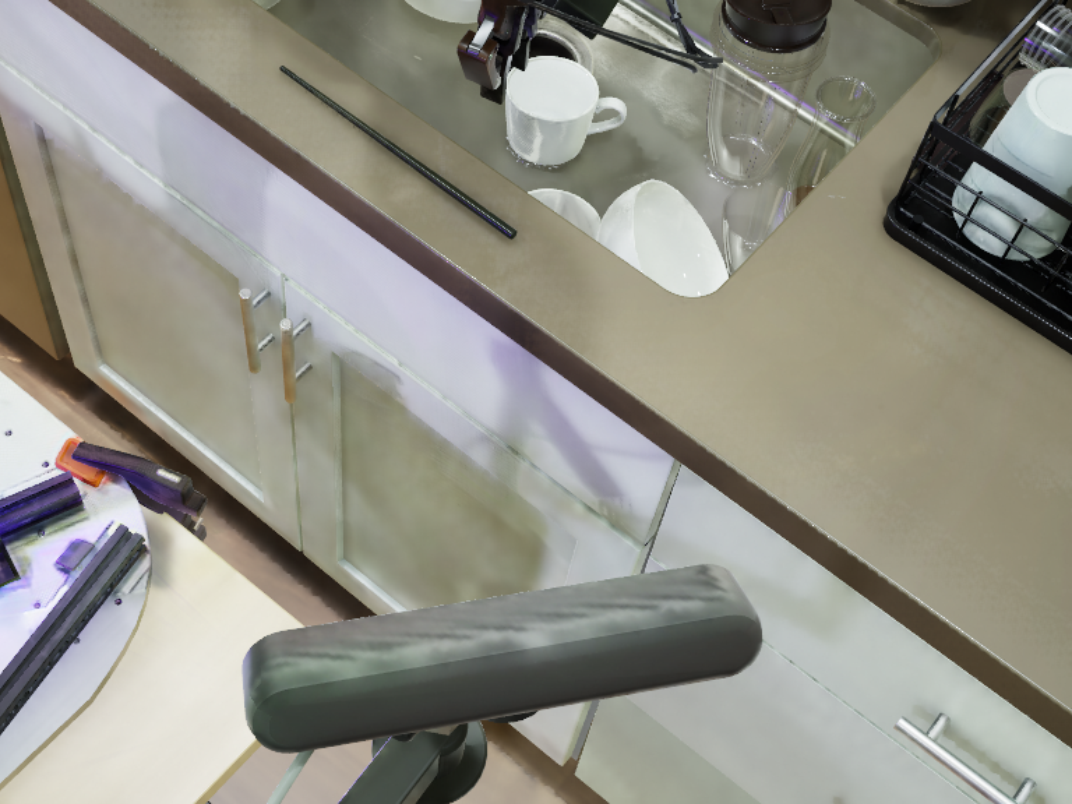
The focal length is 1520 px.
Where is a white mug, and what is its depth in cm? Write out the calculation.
Pixel: (563, 85)
Endpoints: (506, 146), (592, 75)
Span in the image = √((592 - 506)² + (146 - 75)²) = 112 px
True span ≈ 10.8 cm
Depth = focal length · true span / span in the image = 1520 · 10.8 / 112 = 146.6 cm
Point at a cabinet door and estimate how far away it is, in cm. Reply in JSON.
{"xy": [179, 355], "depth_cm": 173.1}
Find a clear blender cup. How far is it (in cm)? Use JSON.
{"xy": [778, 87], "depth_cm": 134.2}
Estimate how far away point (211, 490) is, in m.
2.052
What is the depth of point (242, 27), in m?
1.262
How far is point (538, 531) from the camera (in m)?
1.413
